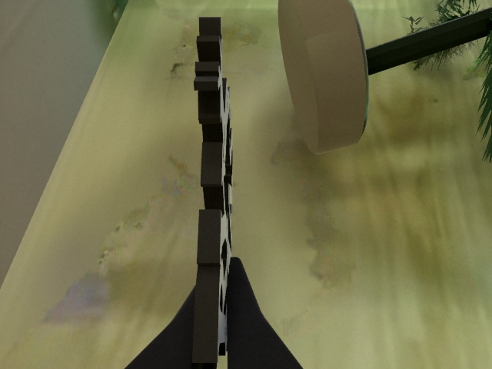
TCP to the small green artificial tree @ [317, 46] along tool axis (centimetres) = 6.0
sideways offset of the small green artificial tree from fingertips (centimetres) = 3.3 right
